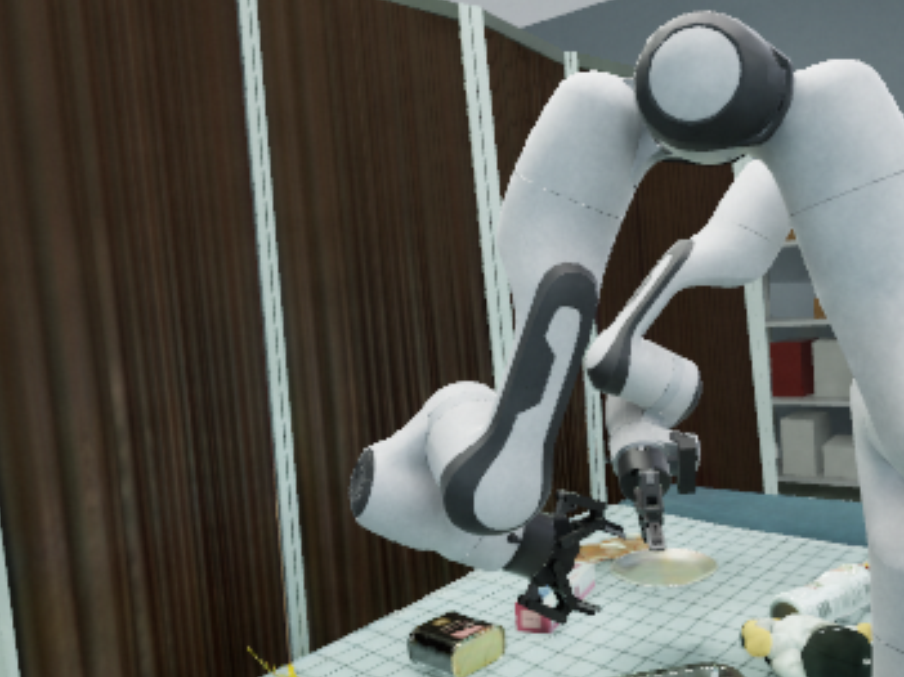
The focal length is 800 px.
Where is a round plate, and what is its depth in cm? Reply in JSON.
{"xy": [658, 570], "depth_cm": 101.3}
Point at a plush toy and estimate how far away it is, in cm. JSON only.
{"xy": [833, 673], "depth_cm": 87.6}
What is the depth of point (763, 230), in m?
1.13
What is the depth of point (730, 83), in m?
0.59
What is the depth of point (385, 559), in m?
1.35
